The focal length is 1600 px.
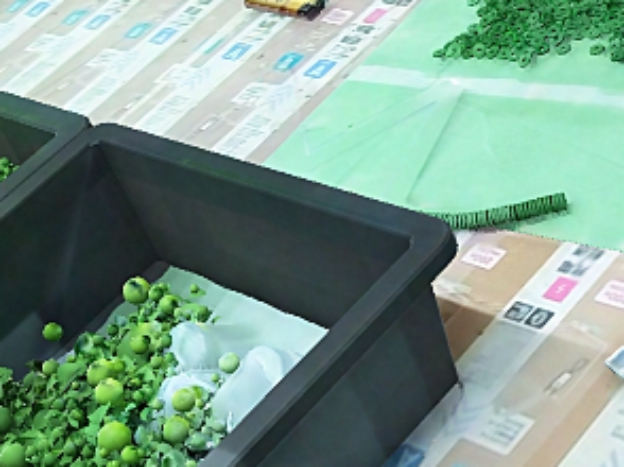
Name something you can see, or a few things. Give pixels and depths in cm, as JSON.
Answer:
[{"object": "dark grey bin", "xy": [321, 436], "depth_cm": 74.7}, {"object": "yellow lighter", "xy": [289, 5], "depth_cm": 119.3}]

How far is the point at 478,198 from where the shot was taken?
92.5 centimetres

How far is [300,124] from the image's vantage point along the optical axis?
3.520ft

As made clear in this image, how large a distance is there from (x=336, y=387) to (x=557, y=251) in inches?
7.03

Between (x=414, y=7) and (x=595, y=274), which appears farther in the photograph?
(x=414, y=7)

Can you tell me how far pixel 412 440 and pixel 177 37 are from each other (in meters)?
0.545

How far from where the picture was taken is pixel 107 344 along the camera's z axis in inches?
35.28

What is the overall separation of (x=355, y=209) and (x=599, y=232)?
146 millimetres

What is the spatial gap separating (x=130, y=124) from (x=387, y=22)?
203 mm

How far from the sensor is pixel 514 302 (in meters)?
0.843

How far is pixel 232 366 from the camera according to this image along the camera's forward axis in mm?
802

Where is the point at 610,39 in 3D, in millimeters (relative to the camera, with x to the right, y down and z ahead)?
(186, -121, 988)

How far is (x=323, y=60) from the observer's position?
1.126 metres

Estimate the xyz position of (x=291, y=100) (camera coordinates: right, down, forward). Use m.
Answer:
(-0.014, -0.091, 1.101)

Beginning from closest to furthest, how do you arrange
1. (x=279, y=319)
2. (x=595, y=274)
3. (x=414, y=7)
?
(x=595, y=274) → (x=279, y=319) → (x=414, y=7)

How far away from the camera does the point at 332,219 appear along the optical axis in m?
0.805

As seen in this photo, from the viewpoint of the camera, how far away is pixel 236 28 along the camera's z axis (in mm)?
1220
